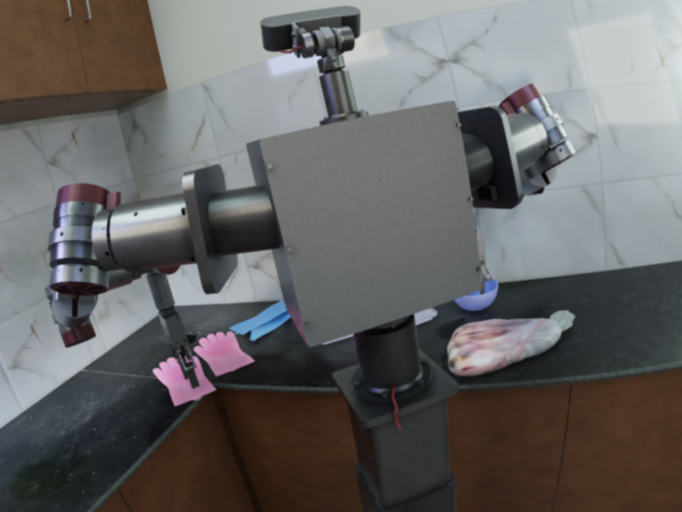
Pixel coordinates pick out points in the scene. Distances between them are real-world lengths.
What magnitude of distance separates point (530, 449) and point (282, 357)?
2.508 ft

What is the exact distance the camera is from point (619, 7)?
1.099 metres

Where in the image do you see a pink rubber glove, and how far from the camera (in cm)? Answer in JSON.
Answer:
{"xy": [227, 349], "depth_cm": 141.0}

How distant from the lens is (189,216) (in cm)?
52.1

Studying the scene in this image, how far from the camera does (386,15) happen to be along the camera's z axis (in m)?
1.317

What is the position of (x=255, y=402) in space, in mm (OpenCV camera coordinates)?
(-245, 436, 1267)

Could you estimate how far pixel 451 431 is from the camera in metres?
1.113

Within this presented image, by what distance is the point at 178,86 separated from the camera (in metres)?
1.591

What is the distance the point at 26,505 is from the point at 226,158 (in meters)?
1.345

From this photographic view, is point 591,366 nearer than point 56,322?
No

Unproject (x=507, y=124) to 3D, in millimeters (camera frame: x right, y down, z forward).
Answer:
(257, -194, 631)

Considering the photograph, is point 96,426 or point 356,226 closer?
point 356,226

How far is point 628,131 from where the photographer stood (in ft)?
4.022

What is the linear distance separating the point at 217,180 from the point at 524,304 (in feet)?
3.454

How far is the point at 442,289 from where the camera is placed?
0.630 m

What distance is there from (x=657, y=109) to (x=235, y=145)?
151.5cm

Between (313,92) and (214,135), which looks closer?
(313,92)

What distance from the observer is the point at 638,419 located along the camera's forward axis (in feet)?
3.131
